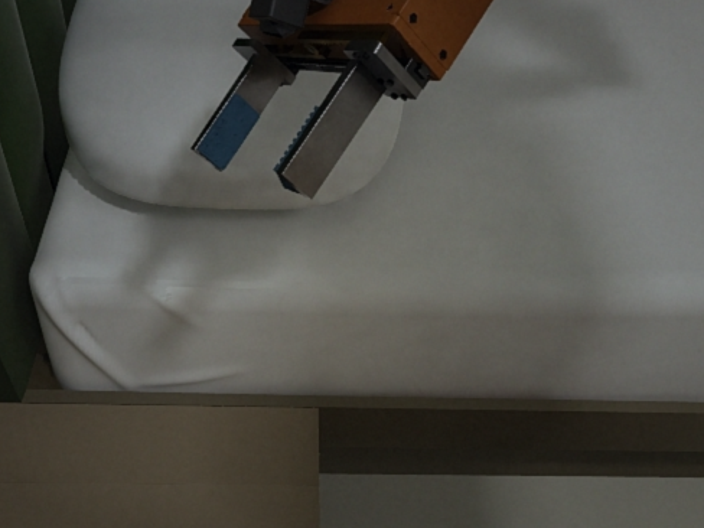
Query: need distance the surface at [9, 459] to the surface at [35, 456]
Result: Roughly 28 millimetres.
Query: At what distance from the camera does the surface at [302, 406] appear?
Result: About 964 millimetres.
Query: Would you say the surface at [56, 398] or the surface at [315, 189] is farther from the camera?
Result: The surface at [56, 398], I'd say.
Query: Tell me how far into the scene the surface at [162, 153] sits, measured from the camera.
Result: I'd say 824 millimetres.
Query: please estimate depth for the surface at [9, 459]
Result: It's about 886 millimetres away.
